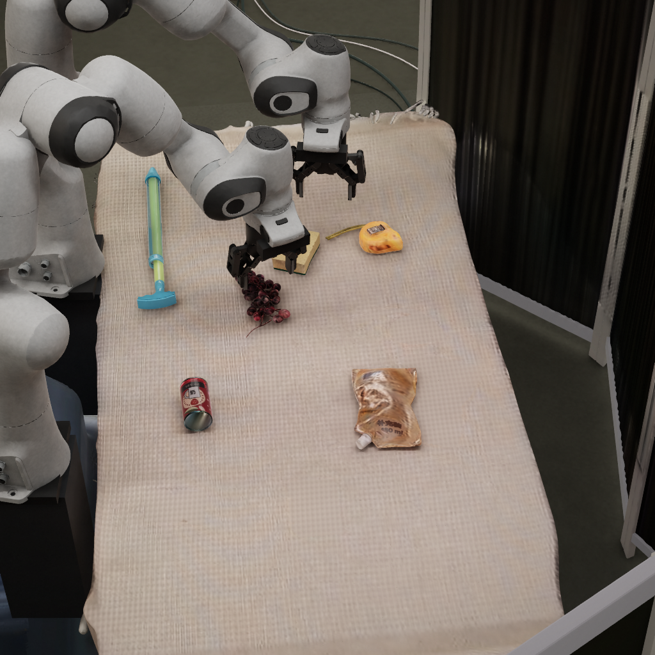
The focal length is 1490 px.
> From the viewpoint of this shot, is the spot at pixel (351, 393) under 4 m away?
Yep
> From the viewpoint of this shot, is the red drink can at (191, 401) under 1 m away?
Nope
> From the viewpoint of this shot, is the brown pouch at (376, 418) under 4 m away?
Yep
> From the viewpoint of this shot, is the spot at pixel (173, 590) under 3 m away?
Yep
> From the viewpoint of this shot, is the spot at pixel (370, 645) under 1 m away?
Nope
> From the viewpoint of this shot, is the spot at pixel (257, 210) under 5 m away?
Yep
